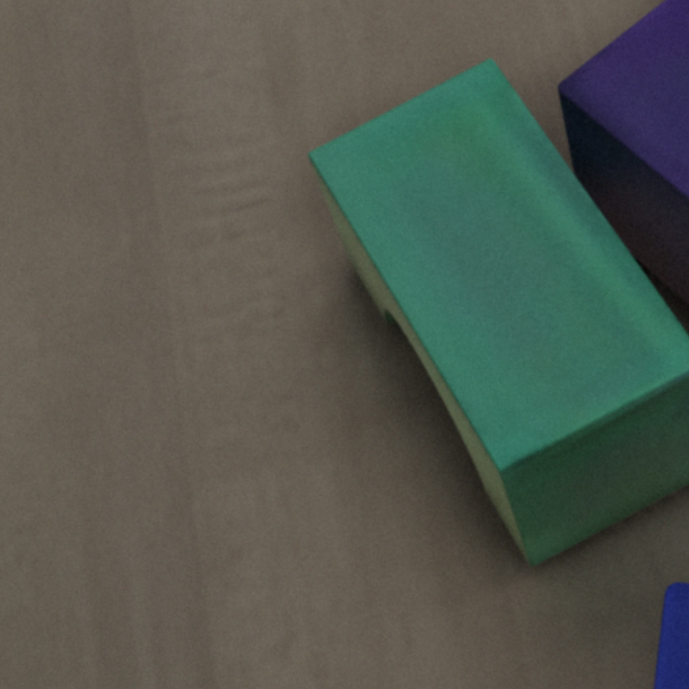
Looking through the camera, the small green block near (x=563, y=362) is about 30.8 centimetres away.
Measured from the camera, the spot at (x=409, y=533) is 34.2 centimetres away.
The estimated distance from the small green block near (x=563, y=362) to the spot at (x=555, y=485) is 2.0 centimetres.
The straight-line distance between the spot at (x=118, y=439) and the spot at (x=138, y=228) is 4.7 centimetres.
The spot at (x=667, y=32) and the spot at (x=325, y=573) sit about 11.2 centimetres from each other.
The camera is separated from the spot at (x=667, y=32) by 33.6 centimetres.
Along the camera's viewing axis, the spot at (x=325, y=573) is 34.2 centimetres out.
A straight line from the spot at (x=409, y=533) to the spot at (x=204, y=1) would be 13.5 centimetres long.
